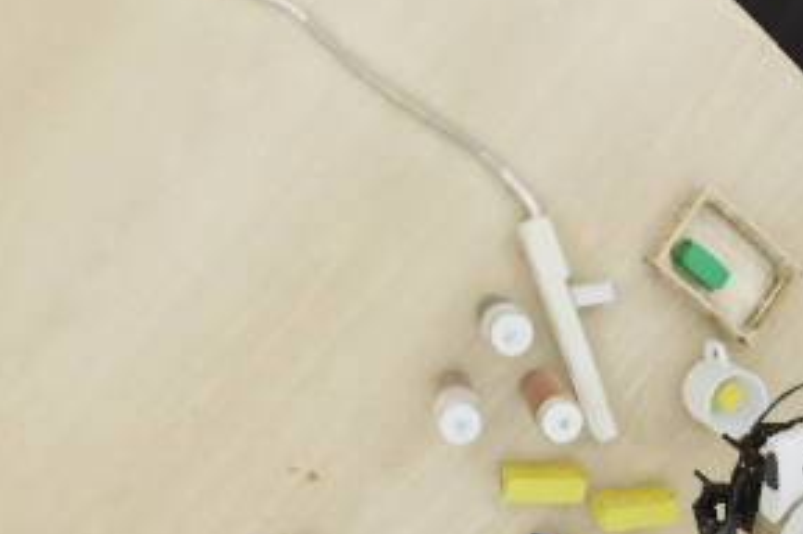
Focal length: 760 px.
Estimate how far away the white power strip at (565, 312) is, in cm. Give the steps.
Actual size ~ 26.4 cm
Edges: (532, 219), (610, 439)
Apparent size = sqrt((610 - 532)**2 + (439 - 219)**2) = 233 px
Depth = focal length * actual size / apparent size = 760 * 26.4 / 233 = 86.1 cm
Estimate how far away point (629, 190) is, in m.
0.838
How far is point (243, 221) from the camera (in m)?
0.862
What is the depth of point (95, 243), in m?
0.872
